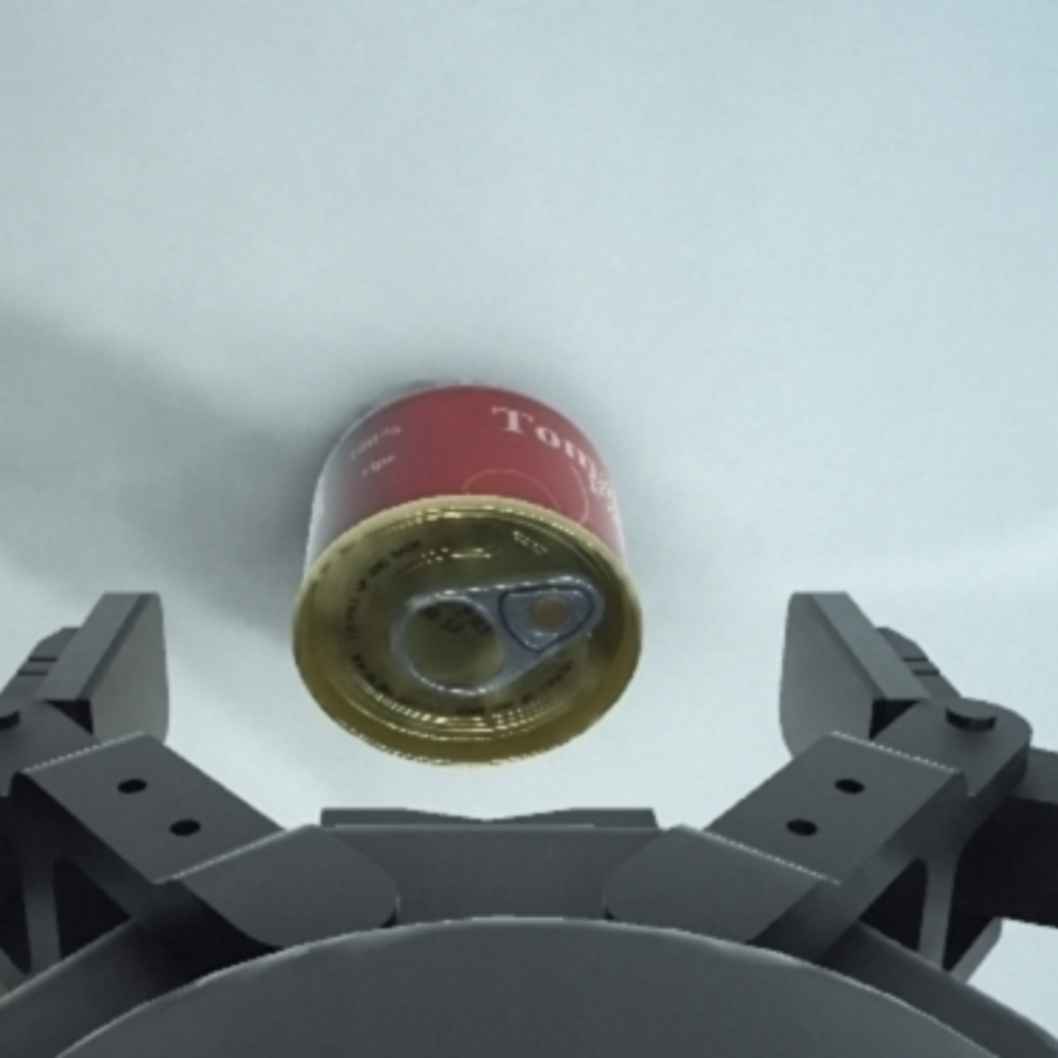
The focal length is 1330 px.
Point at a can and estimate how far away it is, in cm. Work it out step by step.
Pixel: (440, 569)
Endpoints: (441, 765), (512, 391)
Apparent size = sqrt((512 - 441)^2 + (765 - 391)^2) = 381 px
Physical size: about 6.1 cm
Distance from the camera = focal length * physical size / apparent size = 1330 * 6.1 / 381 = 21.3 cm
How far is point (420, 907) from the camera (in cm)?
10.7
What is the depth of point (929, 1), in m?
0.179
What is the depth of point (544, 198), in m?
0.196
